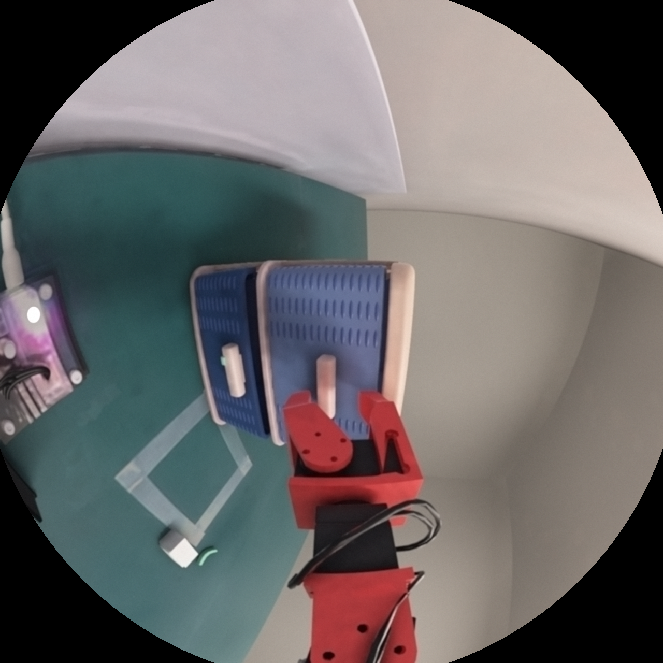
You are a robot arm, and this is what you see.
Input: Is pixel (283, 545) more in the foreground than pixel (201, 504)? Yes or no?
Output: no
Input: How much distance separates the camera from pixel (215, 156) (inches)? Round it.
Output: 6 inches
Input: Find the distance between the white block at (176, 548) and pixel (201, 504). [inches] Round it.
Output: 2 inches
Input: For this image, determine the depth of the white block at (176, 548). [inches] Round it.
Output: 4 inches
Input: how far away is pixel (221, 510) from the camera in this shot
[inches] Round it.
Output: 7 inches
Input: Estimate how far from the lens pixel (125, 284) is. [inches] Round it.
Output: 4 inches
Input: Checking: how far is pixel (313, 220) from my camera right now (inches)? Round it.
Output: 14 inches
